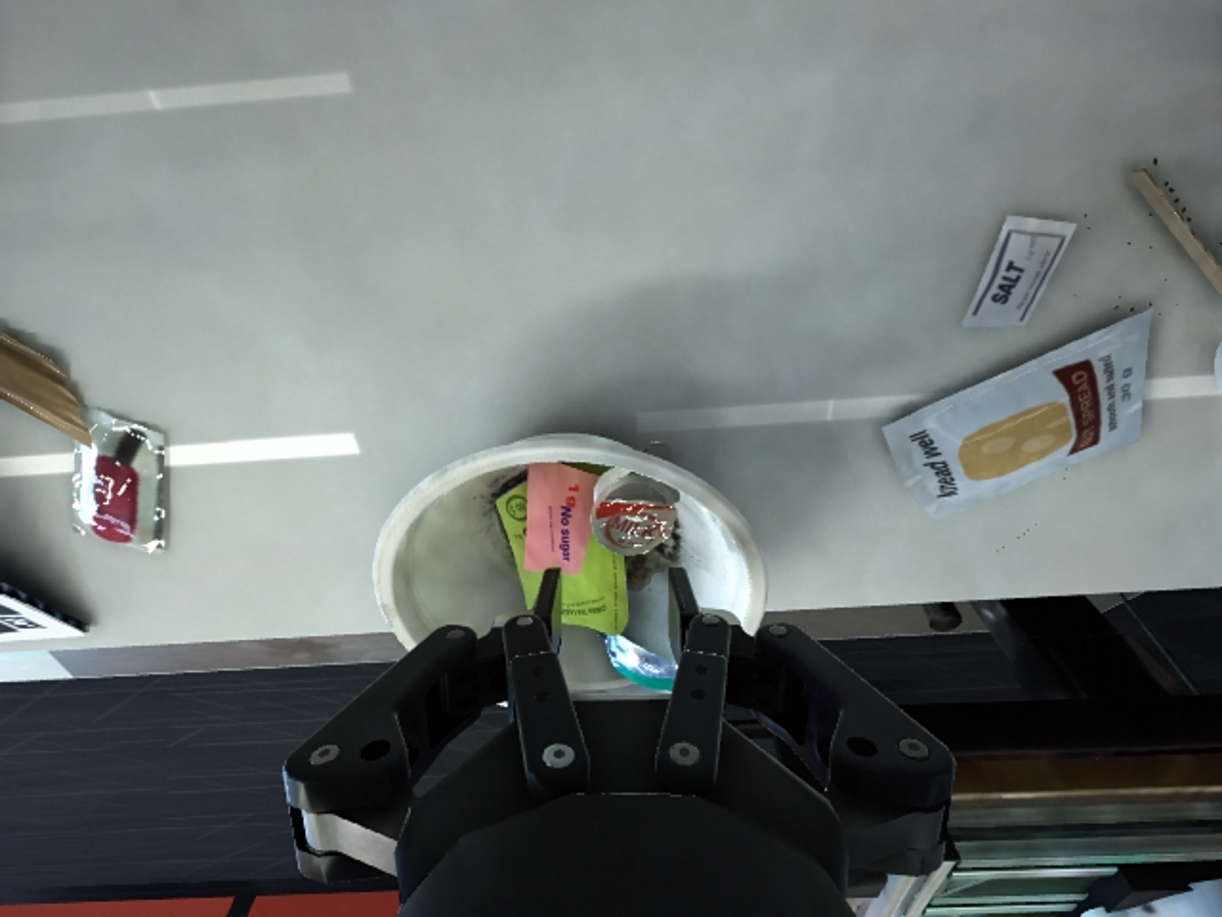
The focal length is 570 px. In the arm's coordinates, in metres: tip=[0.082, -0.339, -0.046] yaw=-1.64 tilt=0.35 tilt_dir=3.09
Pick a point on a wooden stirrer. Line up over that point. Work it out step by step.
Wooden stirrer: pixel (1144, 188)
Where the gripper would land: (615, 522)
Offset right in the picture ≈ 0.175 m
Offset up in the picture ≈ 0.130 m
Picture right, in the arm's axes = (cos(yaw), sin(yaw)) = (cos(-1.64), sin(-1.64)) = (-0.069, -0.998)
Picture up, in the arm's axes = (-sin(yaw), cos(yaw)) = (0.998, -0.069)
Move = offset right · picture right + offset up · picture up = 0.175 · (-0.069, -0.998) + 0.130 · (0.998, -0.069) = (0.118, -0.184) m
New position = tip + move = (0.082, -0.339) + (0.118, -0.184) = (0.200, -0.523) m
Length of the move = √(0.118² + (-0.184)²) = 0.219 m
Lined up already (within 0.02 m)? 0.219 ≥ 0.02, so no
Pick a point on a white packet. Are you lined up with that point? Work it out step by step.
White packet: pixel (1054, 428)
Where the gripper would land: (615, 522)
Offset right in the picture ≈ 0.182 m
Offset up in the picture ≈ 0.041 m
Picture right, in the arm's axes = (cos(yaw), sin(yaw)) = (cos(-1.64), sin(-1.64)) = (-0.069, -0.998)
Picture up, in the arm's axes = (-sin(yaw), cos(yaw)) = (0.998, -0.069)
Move = offset right · picture right + offset up · picture up = 0.182 · (-0.069, -0.998) + 0.041 · (0.998, -0.069) = (0.028, -0.184) m
New position = tip + move = (0.082, -0.339) + (0.028, -0.184) = (0.110, -0.523) m
Length of the move = √(0.028² + (-0.184)²) = 0.186 m
Lined up (within 0.02 m)? 0.186 ≥ 0.02, so no
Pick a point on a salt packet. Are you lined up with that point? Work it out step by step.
Salt packet: pixel (1007, 297)
Where the gripper would land: (615, 522)
Offset right in the picture ≈ 0.145 m
Offset up in the picture ≈ 0.093 m
Picture right, in the arm's axes = (cos(yaw), sin(yaw)) = (cos(-1.64), sin(-1.64)) = (-0.069, -0.998)
Picture up, in the arm's axes = (-sin(yaw), cos(yaw)) = (0.998, -0.069)
Move = offset right · picture right + offset up · picture up = 0.145 · (-0.069, -0.998) + 0.093 · (0.998, -0.069) = (0.083, -0.151) m
New position = tip + move = (0.082, -0.339) + (0.083, -0.151) = (0.165, -0.490) m
Length of the move = √(0.083² + (-0.151)²) = 0.172 m
Lined up (within 0.02 m)? 0.172 ≥ 0.02, so no
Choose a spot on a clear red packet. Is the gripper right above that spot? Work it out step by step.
Clear red packet: pixel (128, 476)
Where the gripper would land: (615, 522)
Offset right in the picture ≈ -0.213 m
Offset up in the picture ≈ 0.014 m
Picture right, in the arm's axes = (cos(yaw), sin(yaw)) = (cos(-1.64), sin(-1.64)) = (-0.069, -0.998)
Picture up, in the arm's axes = (-sin(yaw), cos(yaw)) = (0.998, -0.069)
Move = offset right · picture right + offset up · picture up = -0.213 · (-0.069, -0.998) + 0.014 · (0.998, -0.069) = (0.029, 0.212) m
New position = tip + move = (0.082, -0.339) + (0.029, 0.212) = (0.111, -0.127) m
Length of the move = √(0.029² + 0.212²) = 0.214 m
Lined up (within 0.02 m)? 0.214 ≥ 0.02, so no
